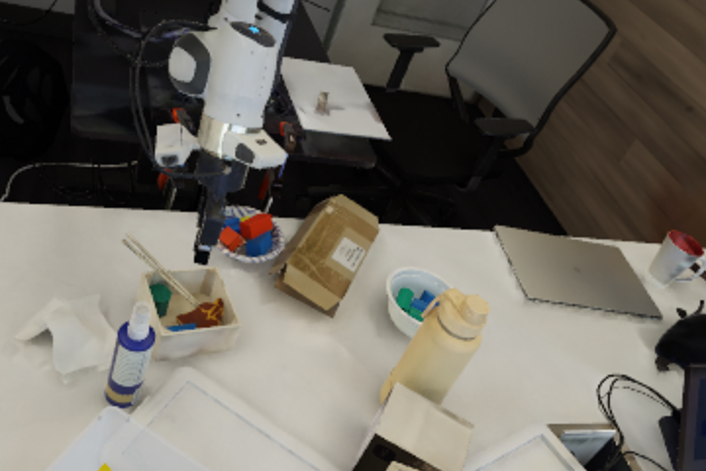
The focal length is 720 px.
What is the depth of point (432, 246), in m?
1.57
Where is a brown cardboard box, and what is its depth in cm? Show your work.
Position in the image: (328, 228)
Opposite edges: (294, 233), (358, 268)
Size in the image = √((358 - 294)² + (268 - 233)²) = 73 px
Actual size ≈ 14.4 cm
Depth = focal length · actual size / size in the image = 720 · 14.4 / 73 = 142.0 cm
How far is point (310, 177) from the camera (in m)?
2.98
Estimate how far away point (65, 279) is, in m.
1.19
